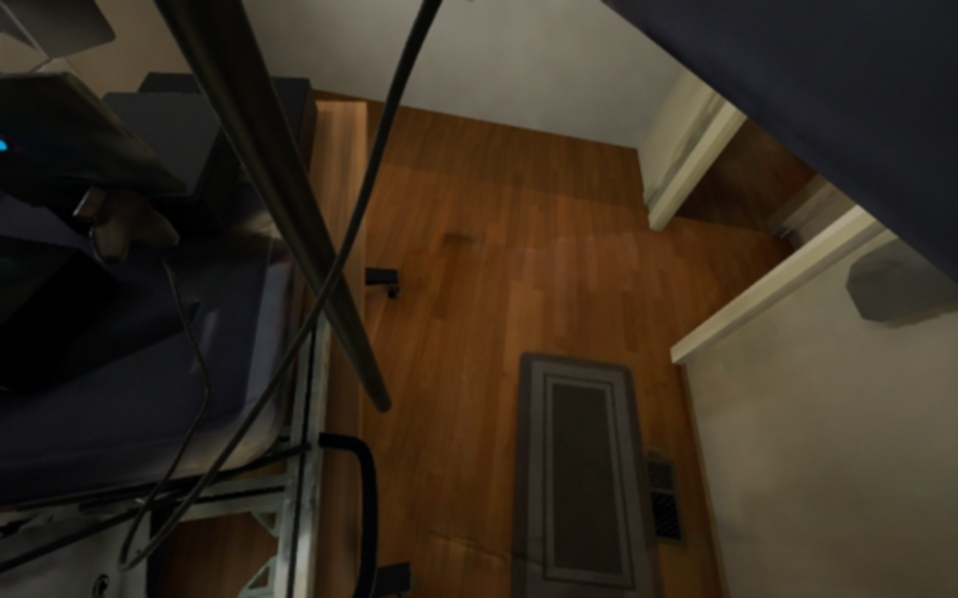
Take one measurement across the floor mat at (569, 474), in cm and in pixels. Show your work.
Physical size ~ 51.6 cm
Edges: (514, 474), (646, 474)
Apparent size = 646 - 514 = 132 px
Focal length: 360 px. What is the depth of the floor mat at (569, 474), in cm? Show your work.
Depth = focal length * physical size / apparent size = 360 * 51.6 / 132 = 140.7 cm
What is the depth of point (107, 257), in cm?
36.8
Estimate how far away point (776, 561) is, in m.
1.059
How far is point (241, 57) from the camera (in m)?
0.139
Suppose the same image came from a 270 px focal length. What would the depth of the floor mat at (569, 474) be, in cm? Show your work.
Depth = focal length * physical size / apparent size = 270 * 51.6 / 132 = 105.5 cm
